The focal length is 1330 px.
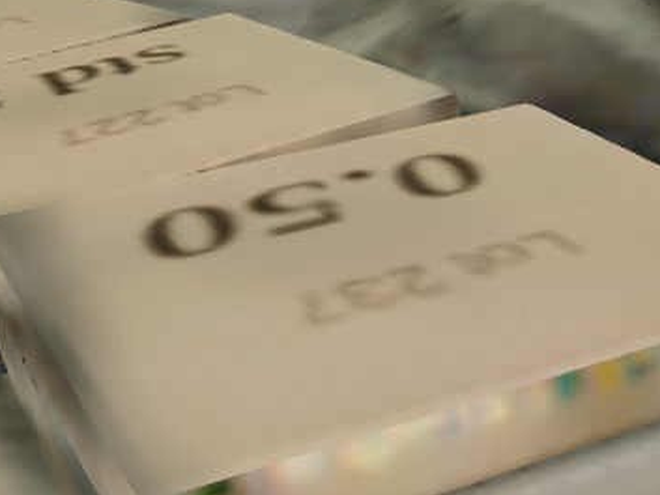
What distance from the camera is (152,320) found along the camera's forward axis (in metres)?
0.149

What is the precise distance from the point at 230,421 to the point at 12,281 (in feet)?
0.154

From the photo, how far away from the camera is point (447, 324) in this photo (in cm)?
14.4

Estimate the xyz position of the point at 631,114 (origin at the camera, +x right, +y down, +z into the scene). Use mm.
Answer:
(56, -25, 245)

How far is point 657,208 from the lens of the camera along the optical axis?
16.9cm

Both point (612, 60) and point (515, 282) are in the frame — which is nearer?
point (515, 282)

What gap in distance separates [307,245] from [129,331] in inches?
1.11

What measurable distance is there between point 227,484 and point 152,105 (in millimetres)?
123

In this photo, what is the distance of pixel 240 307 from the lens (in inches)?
5.94

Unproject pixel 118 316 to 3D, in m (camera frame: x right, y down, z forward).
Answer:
(-0.024, 0.008, 0.151)

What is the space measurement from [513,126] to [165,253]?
6.3 centimetres

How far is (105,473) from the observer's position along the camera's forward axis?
126mm

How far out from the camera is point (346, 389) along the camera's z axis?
0.433ft

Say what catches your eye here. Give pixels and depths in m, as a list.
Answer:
- white packet (556, 284): 0.151 m

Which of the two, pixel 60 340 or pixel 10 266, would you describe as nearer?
pixel 60 340

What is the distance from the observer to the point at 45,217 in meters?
0.180

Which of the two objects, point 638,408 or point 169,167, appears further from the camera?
point 169,167

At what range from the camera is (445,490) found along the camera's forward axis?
0.430 ft
